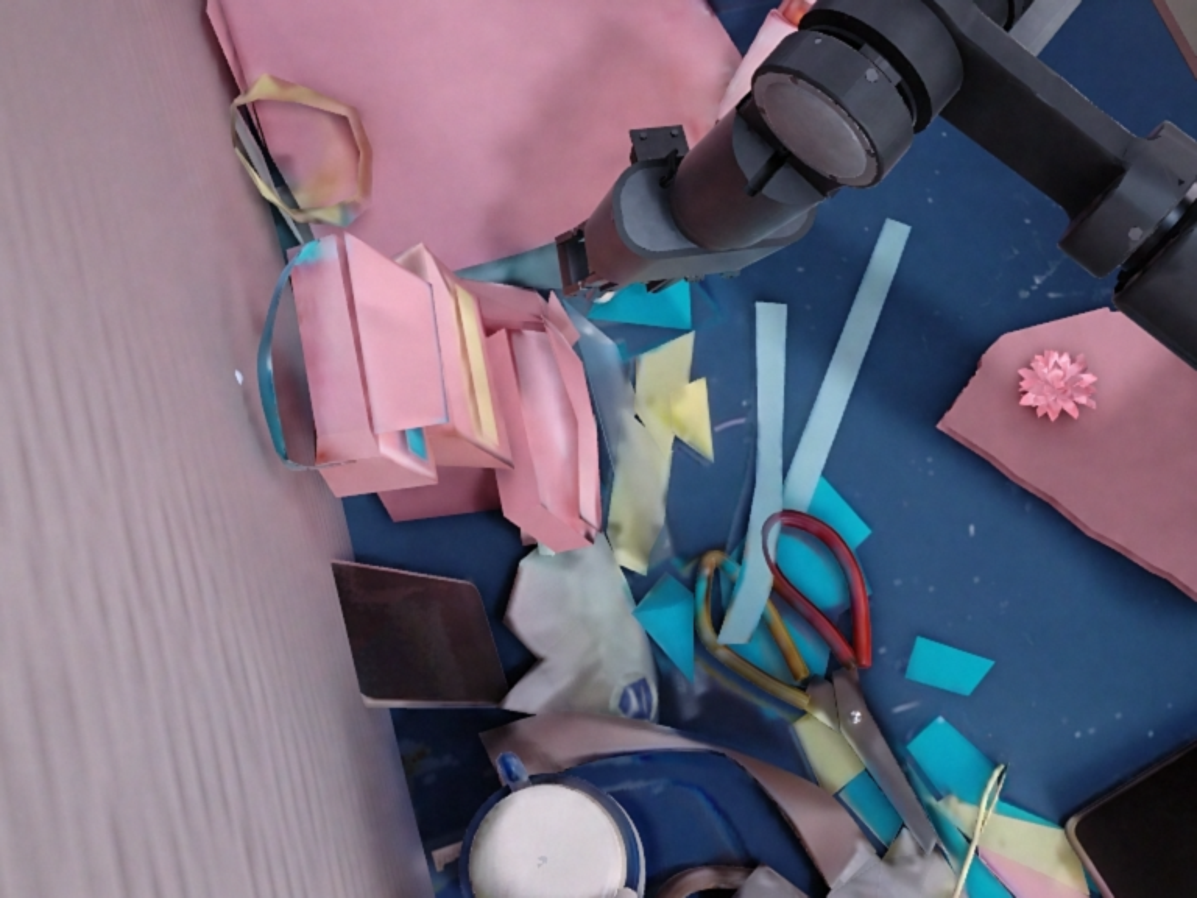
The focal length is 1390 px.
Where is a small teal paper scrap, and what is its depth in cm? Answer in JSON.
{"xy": [921, 668], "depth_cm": 77.4}
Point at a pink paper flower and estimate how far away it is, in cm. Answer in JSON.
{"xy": [1057, 388], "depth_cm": 81.8}
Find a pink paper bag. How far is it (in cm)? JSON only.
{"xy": [371, 321], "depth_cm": 63.3}
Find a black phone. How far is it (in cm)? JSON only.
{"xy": [404, 624], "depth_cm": 71.3}
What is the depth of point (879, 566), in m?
0.795
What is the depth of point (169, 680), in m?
0.357
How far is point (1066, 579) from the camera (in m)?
0.790
